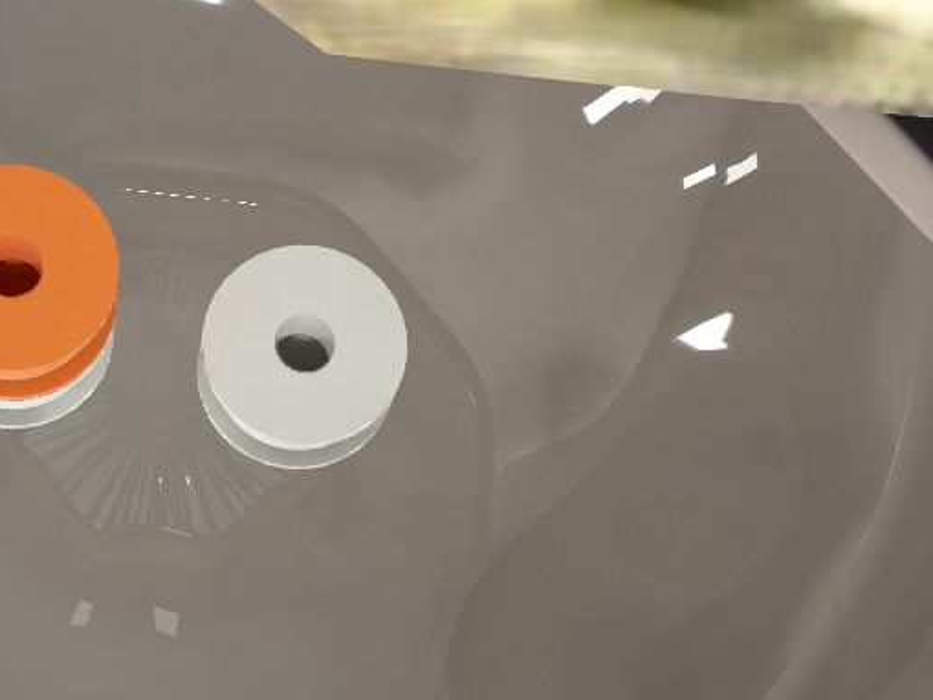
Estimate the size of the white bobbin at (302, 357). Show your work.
Actual size ≈ 2.3 cm
Edge pixels: (302, 245), (302, 468)
Size in pixels = 468 - 245 = 223 px
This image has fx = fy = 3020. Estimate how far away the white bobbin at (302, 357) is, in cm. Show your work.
Distance from the camera = focal length × actual size / size in pixels = 3020 × 2.3 / 223 = 31.1 cm
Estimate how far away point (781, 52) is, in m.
0.105
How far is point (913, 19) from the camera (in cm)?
10.5
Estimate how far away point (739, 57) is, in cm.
10.5
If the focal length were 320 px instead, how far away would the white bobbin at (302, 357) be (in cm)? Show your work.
Distance from the camera = focal length × actual size / size in pixels = 320 × 2.3 / 223 = 3.3 cm
